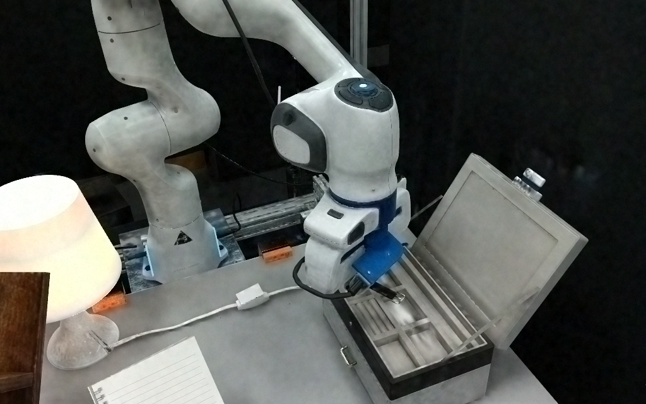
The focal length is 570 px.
Prompt: I'm wondering how far the lamp cable seen at (x=114, y=344) is from the small orange block seen at (x=283, y=252).
[1] 8 inches [2] 25 inches [3] 4 inches [4] 14 inches
Response: 4

Prompt: Compute the depth of the wristwatch seen at (x=383, y=291) in camera coordinates.
[1] 135 inches [2] 83 inches [3] 32 inches [4] 52 inches
Response: 3

Prompt: Estimate the distance between the camera and the lamp cable seen at (x=114, y=344).
[1] 18 inches [2] 9 inches [3] 5 inches [4] 37 inches
Response: 4

Prompt: Please determine how far apart the wristwatch seen at (x=383, y=291) and the white cord switch seen at (x=253, y=293) are.
[1] 50 inches [2] 11 inches [3] 24 inches
Response: 2

Prompt: Check which of point (x=363, y=198) and the white cord switch seen at (x=253, y=293) is farther from the camera.
[1] the white cord switch seen at (x=253, y=293) [2] point (x=363, y=198)
Response: 1

